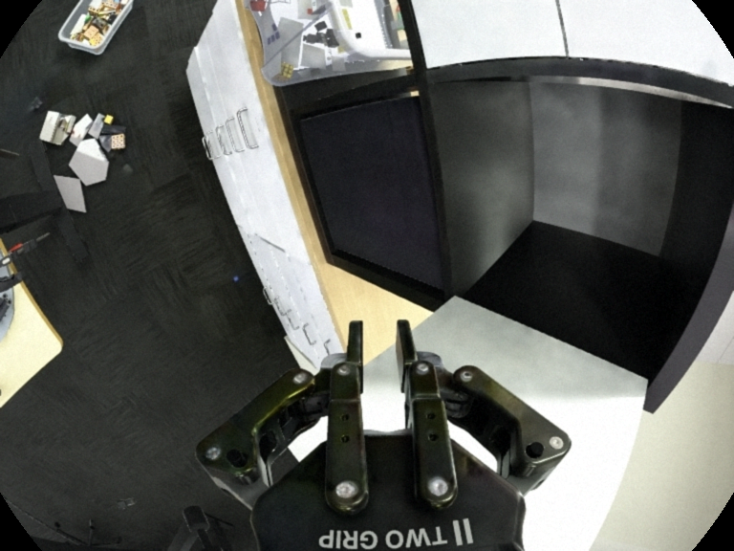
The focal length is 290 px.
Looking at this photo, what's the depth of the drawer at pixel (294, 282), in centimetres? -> It's 98.2 centimetres away.
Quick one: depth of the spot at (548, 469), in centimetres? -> Estimated at 7.2 centimetres.
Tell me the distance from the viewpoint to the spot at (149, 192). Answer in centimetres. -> Close to 105.1 centimetres.
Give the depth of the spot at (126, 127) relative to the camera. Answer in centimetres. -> Around 87.2 centimetres.
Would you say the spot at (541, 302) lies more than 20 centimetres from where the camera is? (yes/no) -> yes
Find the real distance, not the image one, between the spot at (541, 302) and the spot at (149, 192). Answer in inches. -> Best guess: 58.6 inches.
